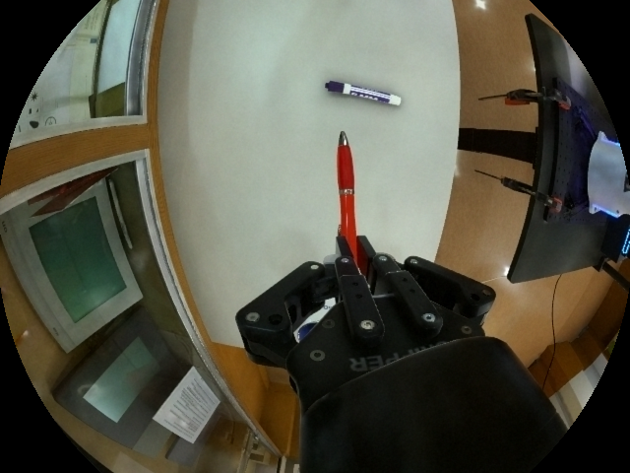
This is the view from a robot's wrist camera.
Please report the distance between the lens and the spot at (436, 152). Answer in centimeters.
32.5 cm
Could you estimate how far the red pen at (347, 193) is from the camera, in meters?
0.166 m
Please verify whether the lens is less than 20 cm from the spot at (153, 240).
No
